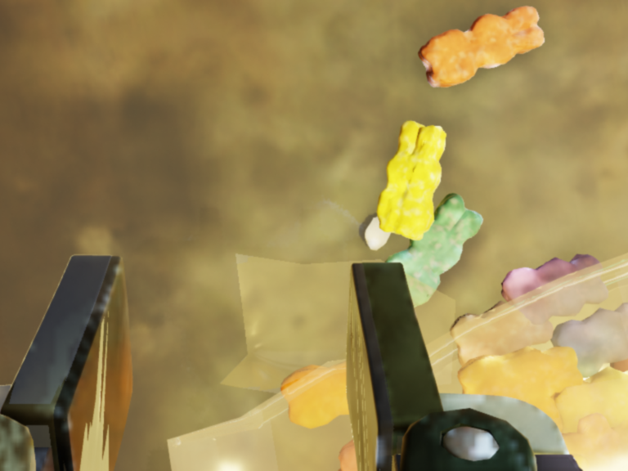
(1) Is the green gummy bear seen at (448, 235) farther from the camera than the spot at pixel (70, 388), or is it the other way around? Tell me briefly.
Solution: The green gummy bear seen at (448, 235) is more distant.
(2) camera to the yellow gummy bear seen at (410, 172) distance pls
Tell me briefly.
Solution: 22.3 cm.
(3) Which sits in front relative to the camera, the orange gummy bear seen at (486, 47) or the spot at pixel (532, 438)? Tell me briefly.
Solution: The spot at pixel (532, 438) is closer to the camera.
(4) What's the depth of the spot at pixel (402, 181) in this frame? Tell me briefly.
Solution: The camera is 22.5 cm from the spot at pixel (402, 181).
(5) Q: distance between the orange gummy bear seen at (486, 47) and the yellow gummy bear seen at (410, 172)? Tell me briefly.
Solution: Looks like 3.5 cm.
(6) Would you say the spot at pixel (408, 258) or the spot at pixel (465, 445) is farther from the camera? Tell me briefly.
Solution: The spot at pixel (408, 258) is the farther one.
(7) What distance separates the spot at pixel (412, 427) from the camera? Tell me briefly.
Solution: 8.5 cm, roughly.
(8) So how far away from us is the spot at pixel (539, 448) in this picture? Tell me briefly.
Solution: Looks like 9.3 cm.
